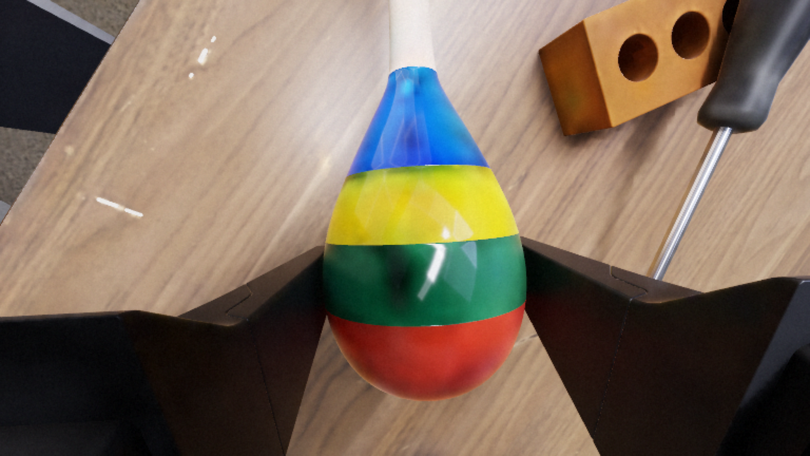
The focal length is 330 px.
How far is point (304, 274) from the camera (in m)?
0.08
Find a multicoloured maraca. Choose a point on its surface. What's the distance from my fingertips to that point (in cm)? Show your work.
Where the fingertips would meet: pixel (414, 256), depth ~ 11.2 cm
Multicoloured maraca: pixel (423, 260), depth ~ 7.3 cm
Ahead = object depth - fingertip depth = 7.3 - 11.2 = -3.9 cm
Right of the fingertips ~ 0.1 cm
Down from the fingertips ~ -0.3 cm
Straight-line distance = sqrt(ahead**2 + right**2 + down**2) = sqrt((-3.9)**2 + 0.1**2 + (-0.3)**2) = 3.9 cm
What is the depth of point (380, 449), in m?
0.21
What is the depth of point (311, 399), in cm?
19.6
